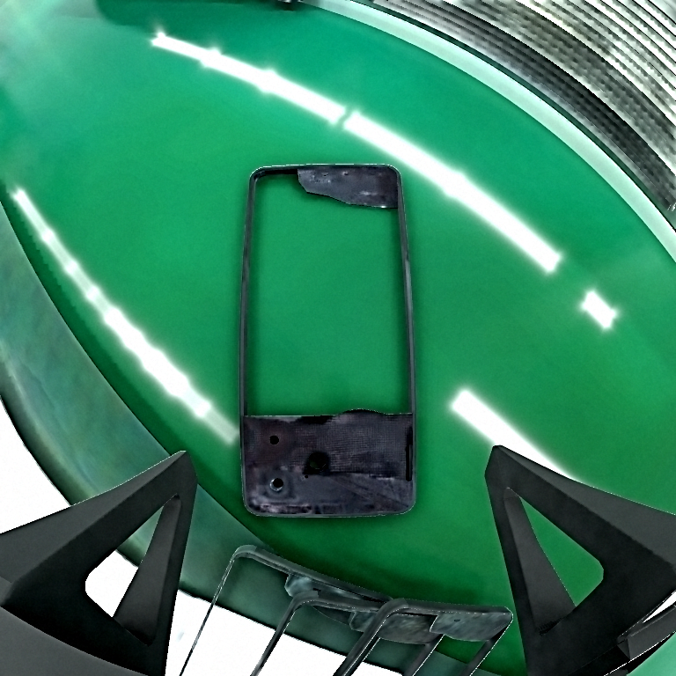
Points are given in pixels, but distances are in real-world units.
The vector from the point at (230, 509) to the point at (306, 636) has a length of 7.7 centimetres.
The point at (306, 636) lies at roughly 12.5 centimetres from the camera.
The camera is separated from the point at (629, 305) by 16.3 centimetres.
